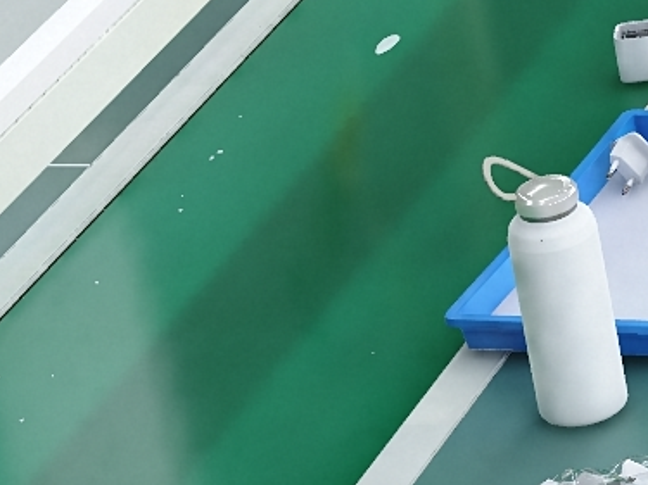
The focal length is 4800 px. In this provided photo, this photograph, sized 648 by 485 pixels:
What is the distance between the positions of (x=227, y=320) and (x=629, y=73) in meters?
0.455

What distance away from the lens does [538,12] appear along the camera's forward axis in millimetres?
4080

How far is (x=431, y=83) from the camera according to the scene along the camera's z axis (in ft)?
13.073

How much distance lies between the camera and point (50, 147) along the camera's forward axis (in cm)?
293.9

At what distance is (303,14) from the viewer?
4.177 metres

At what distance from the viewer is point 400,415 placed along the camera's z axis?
344.3cm

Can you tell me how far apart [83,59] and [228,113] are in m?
1.034

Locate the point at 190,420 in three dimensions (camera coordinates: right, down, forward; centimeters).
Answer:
(-9.7, 13.0, 349.9)

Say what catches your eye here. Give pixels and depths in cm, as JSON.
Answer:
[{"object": "blue tray", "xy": [641, 337], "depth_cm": 342.7}, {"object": "flask", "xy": [559, 351], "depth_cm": 333.2}]

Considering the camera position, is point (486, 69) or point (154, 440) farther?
point (486, 69)

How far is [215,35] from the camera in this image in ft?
13.637

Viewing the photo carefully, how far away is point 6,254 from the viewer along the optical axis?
12.521ft

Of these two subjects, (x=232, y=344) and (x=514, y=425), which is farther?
(x=232, y=344)

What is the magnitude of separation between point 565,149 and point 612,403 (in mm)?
492

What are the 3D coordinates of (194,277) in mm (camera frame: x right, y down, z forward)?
(-100, 27, 3725)

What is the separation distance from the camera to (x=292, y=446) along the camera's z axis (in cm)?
343.1

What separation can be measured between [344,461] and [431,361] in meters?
0.151
